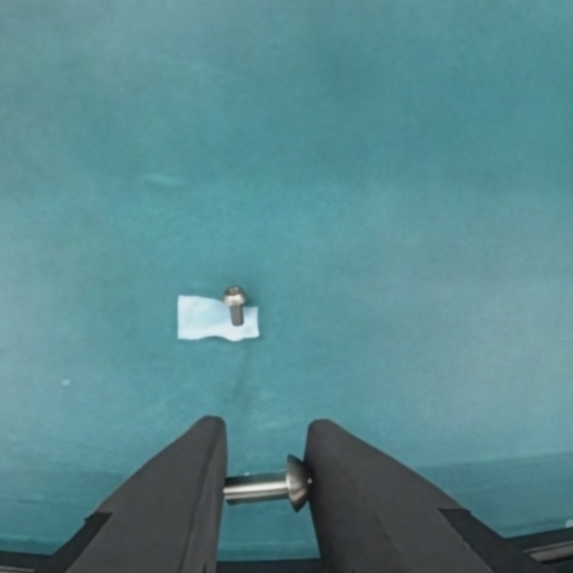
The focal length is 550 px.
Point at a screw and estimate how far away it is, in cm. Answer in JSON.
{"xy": [279, 480], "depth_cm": 7.9}
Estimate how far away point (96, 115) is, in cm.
10.7
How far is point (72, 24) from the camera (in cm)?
9.9
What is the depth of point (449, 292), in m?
0.12
